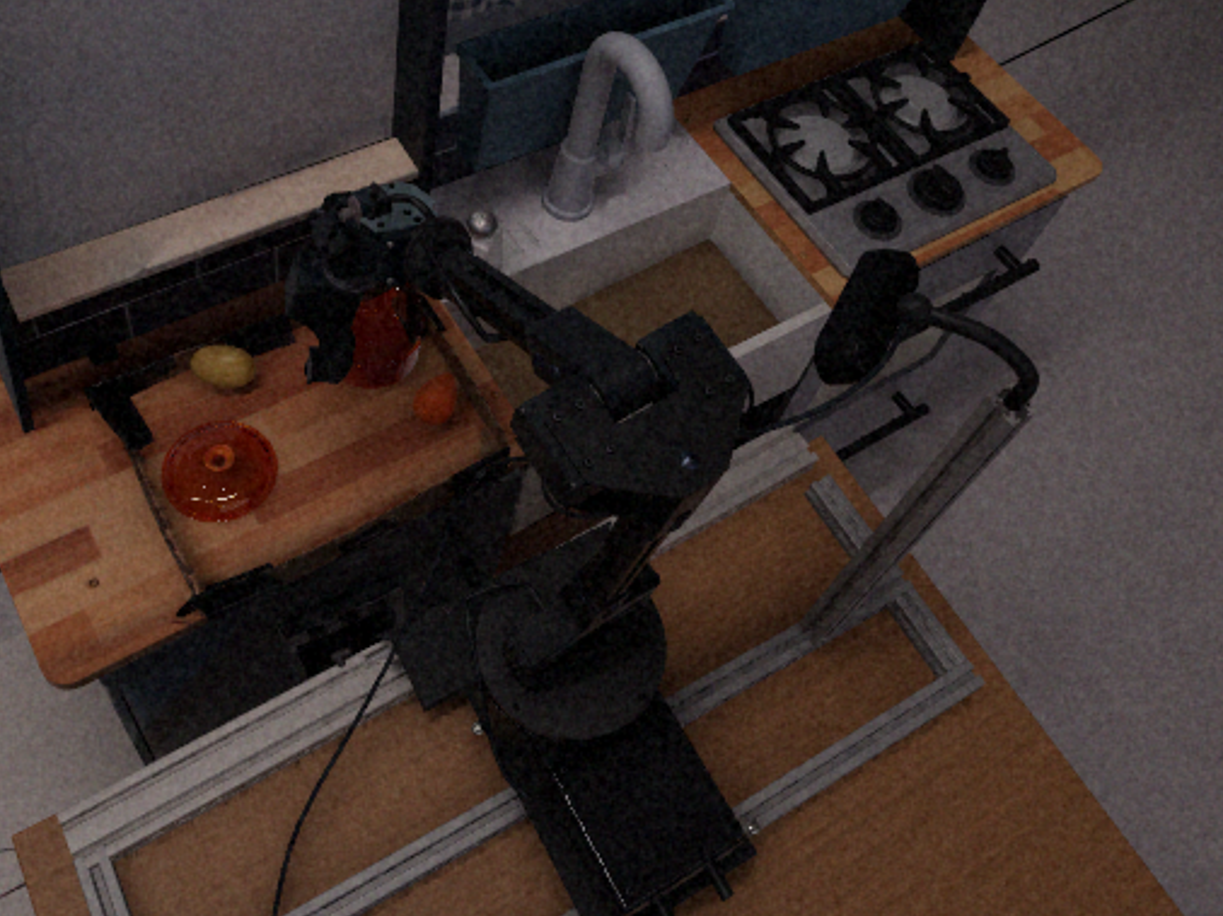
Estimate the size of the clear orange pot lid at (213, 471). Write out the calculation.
Real span ≈ 8.4 cm
Edges: (161, 471), (277, 471)
Span in pixels = 277 − 161 = 116 px
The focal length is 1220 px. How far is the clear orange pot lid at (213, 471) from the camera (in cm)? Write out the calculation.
Depth = focal length × real span / span in pixels = 1220 × 8.4 / 116 = 88.3 cm
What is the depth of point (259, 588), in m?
0.866
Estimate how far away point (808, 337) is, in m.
1.139
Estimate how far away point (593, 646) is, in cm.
76.4
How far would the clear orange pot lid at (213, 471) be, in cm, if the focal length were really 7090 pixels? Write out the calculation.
Depth = focal length × real span / span in pixels = 7090 × 8.4 / 116 = 513.4 cm
